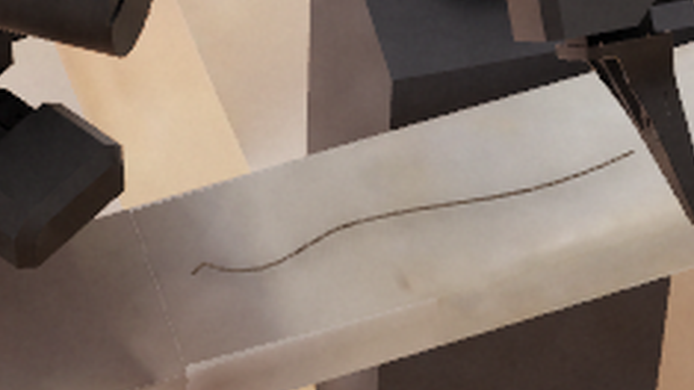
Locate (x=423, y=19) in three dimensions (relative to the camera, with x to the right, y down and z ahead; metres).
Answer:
(0.033, -0.076, 1.991)

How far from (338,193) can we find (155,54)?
568 mm

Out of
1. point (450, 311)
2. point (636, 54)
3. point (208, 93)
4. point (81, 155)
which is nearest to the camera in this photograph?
point (636, 54)

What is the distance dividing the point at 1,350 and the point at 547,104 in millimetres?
263

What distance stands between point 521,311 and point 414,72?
0.118 m

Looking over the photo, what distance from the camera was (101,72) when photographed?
2487 mm

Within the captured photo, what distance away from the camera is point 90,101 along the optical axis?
98.02 inches

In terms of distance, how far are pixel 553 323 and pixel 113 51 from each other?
0.475 meters

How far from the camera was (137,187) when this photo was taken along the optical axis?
2.441 meters

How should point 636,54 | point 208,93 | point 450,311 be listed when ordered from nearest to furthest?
point 636,54 → point 450,311 → point 208,93

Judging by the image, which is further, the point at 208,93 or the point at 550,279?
the point at 208,93

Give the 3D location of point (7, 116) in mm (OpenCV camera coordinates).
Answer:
(-134, -31, 1815)

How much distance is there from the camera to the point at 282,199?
192.7 cm

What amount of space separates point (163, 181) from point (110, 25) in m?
0.722

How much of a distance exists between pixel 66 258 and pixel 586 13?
0.415 meters

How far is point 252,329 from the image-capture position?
6.184ft

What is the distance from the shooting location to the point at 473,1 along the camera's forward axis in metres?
1.998

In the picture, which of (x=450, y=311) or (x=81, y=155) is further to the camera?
(x=450, y=311)

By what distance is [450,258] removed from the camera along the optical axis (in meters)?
1.910

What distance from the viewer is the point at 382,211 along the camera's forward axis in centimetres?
192.5

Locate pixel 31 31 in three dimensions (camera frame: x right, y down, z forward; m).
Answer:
(-0.119, -0.062, 1.726)

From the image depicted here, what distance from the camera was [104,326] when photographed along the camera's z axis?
1.884 metres
